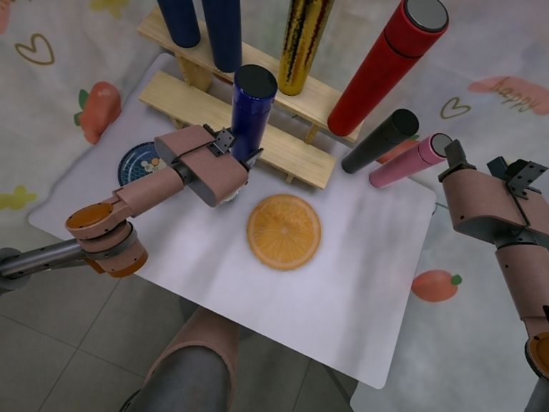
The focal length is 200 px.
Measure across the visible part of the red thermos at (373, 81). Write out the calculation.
True size ≈ 17.9 cm
Edges: (336, 135), (395, 52)
Apparent size = √((395 − 336)² + (135 − 52)²) = 102 px
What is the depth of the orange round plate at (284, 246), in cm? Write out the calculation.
True size ≈ 20.8 cm
Edges: (283, 194), (283, 269)
Apparent size = 269 − 194 = 75 px
Depth = focal length × true size / apparent size = 200 × 20.8 / 75 = 55.5 cm
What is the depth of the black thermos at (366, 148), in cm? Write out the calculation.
True size ≈ 6.1 cm
Edges: (361, 142), (375, 160)
Apparent size = √((375 − 361)² + (160 − 142)²) = 23 px
Depth = focal length × true size / apparent size = 200 × 6.1 / 23 = 53.0 cm
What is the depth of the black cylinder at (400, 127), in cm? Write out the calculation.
True size ≈ 6.2 cm
Edges: (391, 113), (408, 138)
Apparent size = √((408 − 391)² + (138 − 113)²) = 30 px
Depth = focal length × true size / apparent size = 200 × 6.2 / 30 = 41.3 cm
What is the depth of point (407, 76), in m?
0.421
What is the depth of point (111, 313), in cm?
109.0
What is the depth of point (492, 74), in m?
0.358
